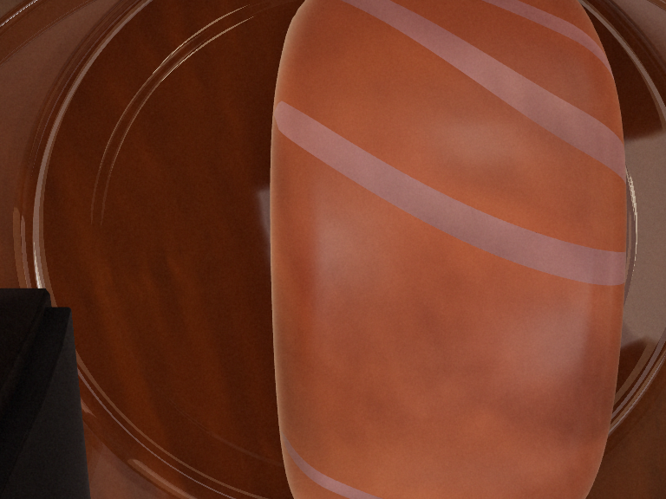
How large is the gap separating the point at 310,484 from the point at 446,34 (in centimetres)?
4.1

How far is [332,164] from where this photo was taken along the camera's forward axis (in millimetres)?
77

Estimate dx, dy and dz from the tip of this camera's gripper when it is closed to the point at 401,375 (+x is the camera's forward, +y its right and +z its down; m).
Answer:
(0.003, 0.002, -0.003)

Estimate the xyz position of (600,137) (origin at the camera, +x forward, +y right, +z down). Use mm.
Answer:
(77, 21, -9)

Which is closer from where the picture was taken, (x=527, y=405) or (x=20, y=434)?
(x=20, y=434)

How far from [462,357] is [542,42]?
0.026 meters

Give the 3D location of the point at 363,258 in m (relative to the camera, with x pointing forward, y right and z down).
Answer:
(0.077, 0.002, 0.001)

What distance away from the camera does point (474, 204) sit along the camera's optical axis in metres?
0.076

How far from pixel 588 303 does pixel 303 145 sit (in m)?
0.026

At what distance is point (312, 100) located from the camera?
7.8 centimetres

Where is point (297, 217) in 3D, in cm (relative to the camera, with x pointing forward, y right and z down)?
(7.8, -0.3, -0.3)

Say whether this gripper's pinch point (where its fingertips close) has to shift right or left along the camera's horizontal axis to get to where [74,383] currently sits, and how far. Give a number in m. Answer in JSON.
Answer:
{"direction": "left", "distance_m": 0.023}

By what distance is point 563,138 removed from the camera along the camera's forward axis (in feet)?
0.250

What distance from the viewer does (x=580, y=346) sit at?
0.079m

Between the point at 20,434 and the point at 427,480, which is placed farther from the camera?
the point at 427,480

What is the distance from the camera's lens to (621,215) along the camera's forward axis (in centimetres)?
7.9

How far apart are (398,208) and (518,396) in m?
0.019

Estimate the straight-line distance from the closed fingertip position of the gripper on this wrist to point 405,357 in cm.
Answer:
0.6

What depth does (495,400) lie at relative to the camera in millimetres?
80

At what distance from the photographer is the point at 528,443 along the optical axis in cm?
8.2

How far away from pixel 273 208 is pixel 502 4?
0.084ft

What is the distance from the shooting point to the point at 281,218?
3.12 inches
